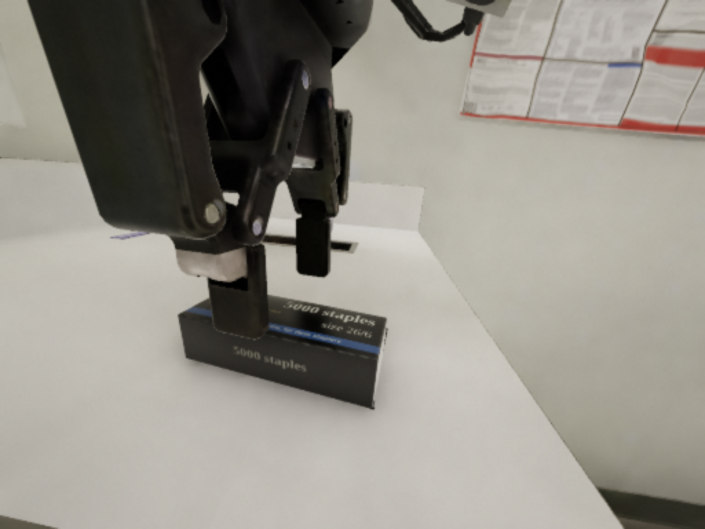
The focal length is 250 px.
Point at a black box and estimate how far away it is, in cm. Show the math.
Location: (302, 332)
Edge pixels: (272, 381), (288, 299)
Apparent size = √((288 − 272)² + (381 − 299)²) = 84 px
Real size ≈ 4.6 cm
Depth = focal length × real size / apparent size = 250 × 4.6 / 84 = 13.7 cm
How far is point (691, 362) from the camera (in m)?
0.65
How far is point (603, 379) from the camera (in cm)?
69.1
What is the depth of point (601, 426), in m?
0.74
